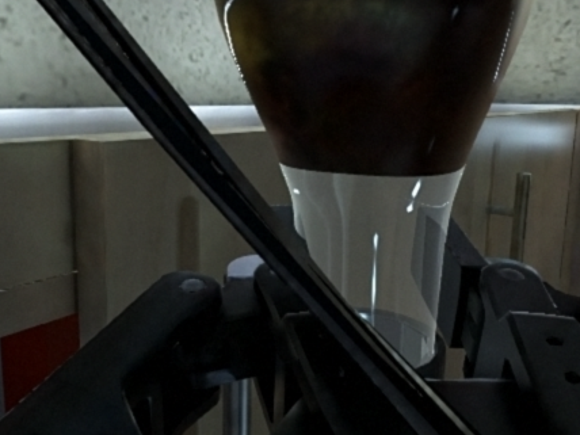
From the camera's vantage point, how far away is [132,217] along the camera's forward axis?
220 mm

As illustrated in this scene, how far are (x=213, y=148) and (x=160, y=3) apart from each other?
0.627 meters

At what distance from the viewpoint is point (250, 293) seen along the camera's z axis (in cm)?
12.8

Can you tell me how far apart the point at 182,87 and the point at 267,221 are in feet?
2.115

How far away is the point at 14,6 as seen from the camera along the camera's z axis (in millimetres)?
468

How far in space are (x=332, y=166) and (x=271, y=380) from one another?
4.8cm

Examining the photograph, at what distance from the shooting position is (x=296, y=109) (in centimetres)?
12.8

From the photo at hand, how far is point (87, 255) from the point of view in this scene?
218 mm

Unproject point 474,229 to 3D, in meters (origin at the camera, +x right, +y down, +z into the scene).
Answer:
(0.167, 0.010, 0.568)

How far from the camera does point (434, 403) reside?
28 millimetres

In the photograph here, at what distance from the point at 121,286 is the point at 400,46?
0.148 m

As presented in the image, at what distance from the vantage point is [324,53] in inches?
4.70

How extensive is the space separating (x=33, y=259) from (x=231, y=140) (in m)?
0.098

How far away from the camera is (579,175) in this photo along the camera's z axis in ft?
3.096

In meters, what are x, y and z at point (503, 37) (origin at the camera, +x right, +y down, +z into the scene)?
(0.040, -0.034, 0.116)

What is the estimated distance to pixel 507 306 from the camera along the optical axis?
0.117 meters

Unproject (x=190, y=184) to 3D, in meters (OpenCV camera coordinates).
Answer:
(-0.042, -0.014, 0.244)
